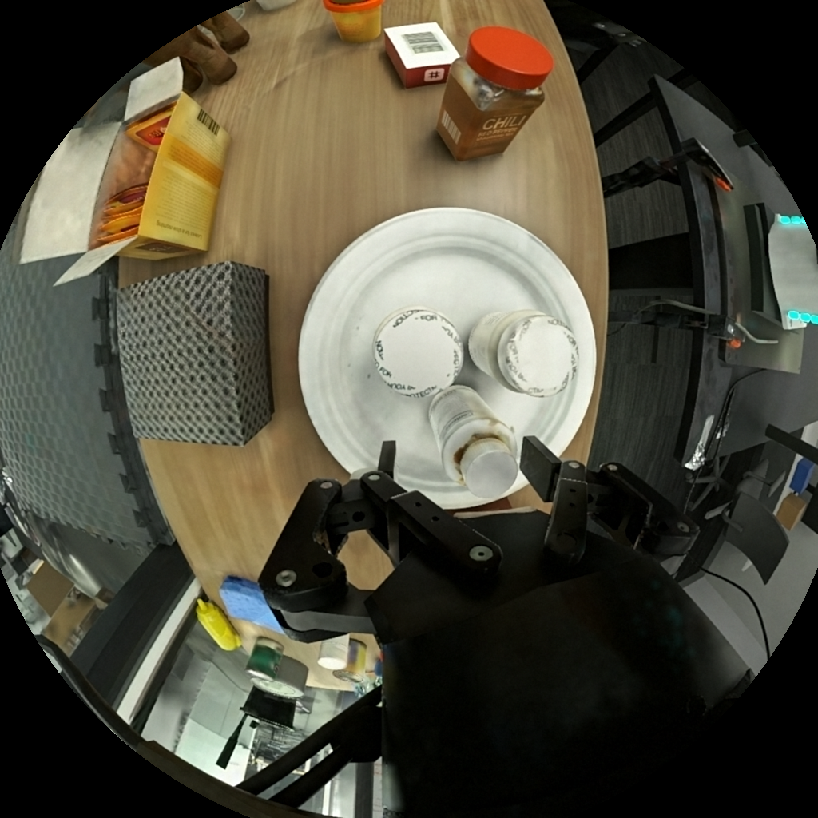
Which way should the end effector shift to line up with the small white red box at (413, 70), left or right?
Left
How far should you strafe to line up with the yellow bottle at (220, 634) in metres?
0.303 m left
What's the along-axis gap between the gripper tips and the yellow bottle at (220, 634) in metres?
0.035 m
Tell me which way, left or right, the TCP should go for the open yellow box at (172, 213).
Left
What lateral offset separates the spot at pixel (414, 148) from the gripper's fingertips in metres?
0.023 m left
Relative to the TCP, is the spot at pixel (173, 586) off to the right?
No
Which gripper-frame move puts the fingers right at the spot at pixel (421, 113) in metres?
0.017 m left; 0.248 m up; 0.061 m forward
